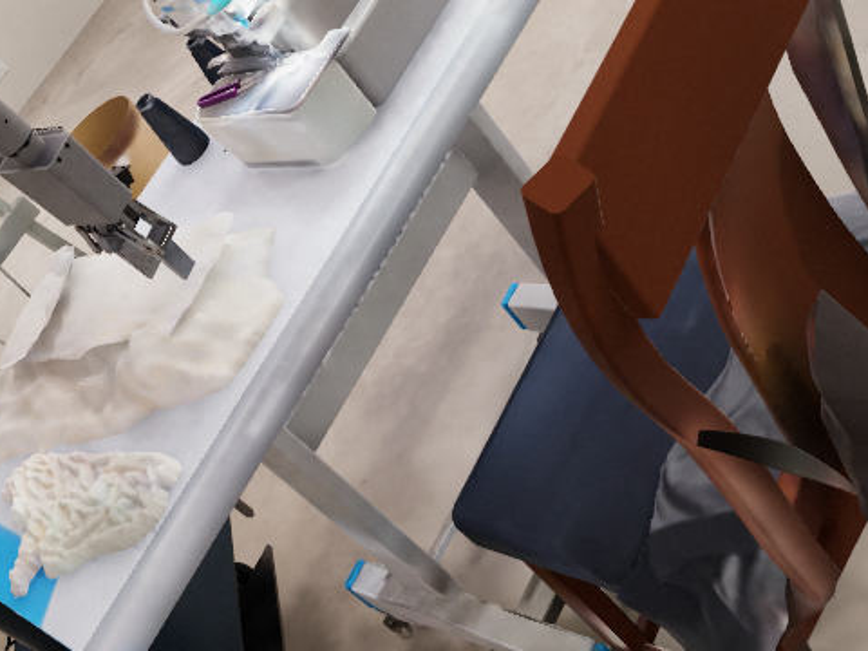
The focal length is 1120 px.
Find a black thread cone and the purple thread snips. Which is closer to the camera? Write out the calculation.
Black thread cone: at (165, 125), depth ≈ 154.0 cm
Purple thread snips: at (217, 94), depth ≈ 136.8 cm
Comparison: 136.8 < 154.0
Closer: purple thread snips
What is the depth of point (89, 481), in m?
1.216
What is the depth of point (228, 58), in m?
1.428
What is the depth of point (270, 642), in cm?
187.8
